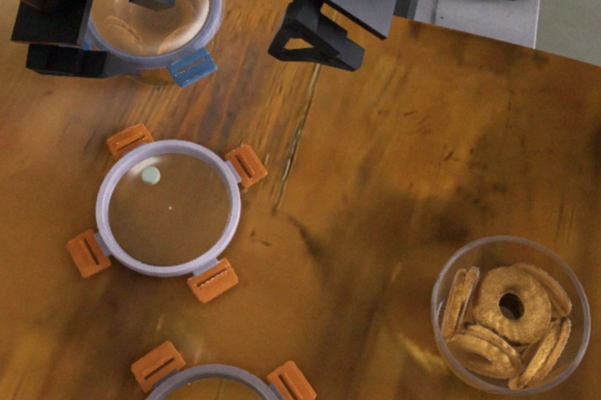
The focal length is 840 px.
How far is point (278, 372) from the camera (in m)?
0.643
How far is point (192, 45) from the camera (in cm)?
69.7
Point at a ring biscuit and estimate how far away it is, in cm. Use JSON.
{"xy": [496, 365], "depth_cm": 62.1}
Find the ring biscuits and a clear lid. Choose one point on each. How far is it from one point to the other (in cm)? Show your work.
Ring biscuits: at (541, 307), depth: about 63.6 cm
Clear lid: at (153, 211), depth: about 69.7 cm
Difference in the image plane: about 31.4 cm
Depth difference = 69.7 - 63.6 = 6.1 cm
Total distance = sqrt(difference in the image plane^2 + depth difference^2) = sqrt(31.4^2 + 6.1^2) = 32.0 cm
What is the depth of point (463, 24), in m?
1.273
